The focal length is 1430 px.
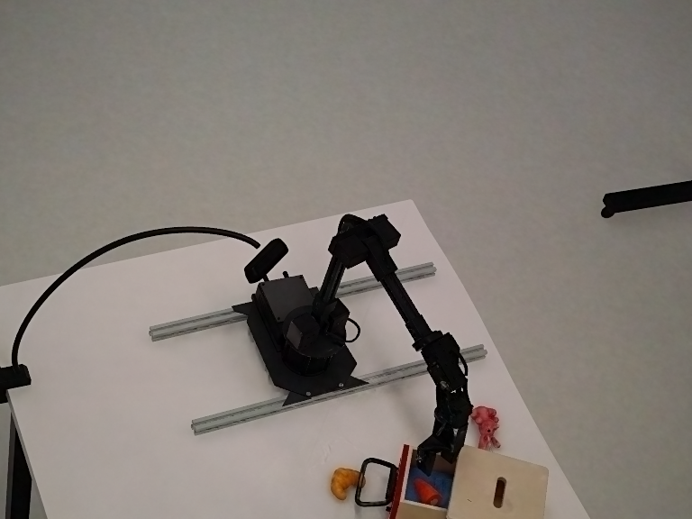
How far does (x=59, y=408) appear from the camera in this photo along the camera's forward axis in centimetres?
240.2

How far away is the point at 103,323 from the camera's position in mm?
2537

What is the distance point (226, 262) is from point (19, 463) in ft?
1.927

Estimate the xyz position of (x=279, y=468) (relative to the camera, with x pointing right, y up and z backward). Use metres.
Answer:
(-0.112, -0.352, -2.414)

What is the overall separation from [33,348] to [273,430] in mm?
438

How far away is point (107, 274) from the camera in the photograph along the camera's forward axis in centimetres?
261.3

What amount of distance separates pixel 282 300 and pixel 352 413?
23.8 cm

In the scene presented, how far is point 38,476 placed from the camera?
230.9 cm

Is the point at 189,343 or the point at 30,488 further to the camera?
the point at 30,488

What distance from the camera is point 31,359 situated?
245.7cm

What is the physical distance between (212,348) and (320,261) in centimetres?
30.9

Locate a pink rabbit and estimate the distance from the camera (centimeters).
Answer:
(480, 420), 252.1 centimeters

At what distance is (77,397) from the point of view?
2423 millimetres

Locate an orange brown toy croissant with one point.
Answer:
(345,478)

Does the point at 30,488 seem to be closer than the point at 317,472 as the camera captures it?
No

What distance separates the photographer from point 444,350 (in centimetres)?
221.7

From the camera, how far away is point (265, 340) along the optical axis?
2556mm

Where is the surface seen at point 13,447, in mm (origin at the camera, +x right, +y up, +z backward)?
(-643, -364, -2771)

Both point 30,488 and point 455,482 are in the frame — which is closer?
point 455,482
